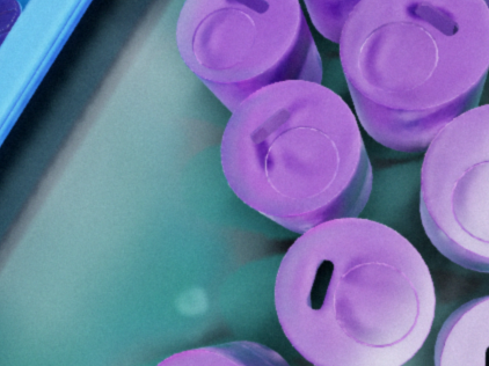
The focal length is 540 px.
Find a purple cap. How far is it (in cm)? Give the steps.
Position in the image: (376, 338)
Edges: (274, 297), (435, 297)
Size in pixels = 435 − 274 = 161 px
Real size ≈ 2.7 cm
Depth = focal length × real size ÷ size in pixels = 540 × 2.7 ÷ 161 = 9.1 cm
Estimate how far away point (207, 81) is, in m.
0.116
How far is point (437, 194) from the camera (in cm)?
9.4
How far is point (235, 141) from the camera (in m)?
0.109
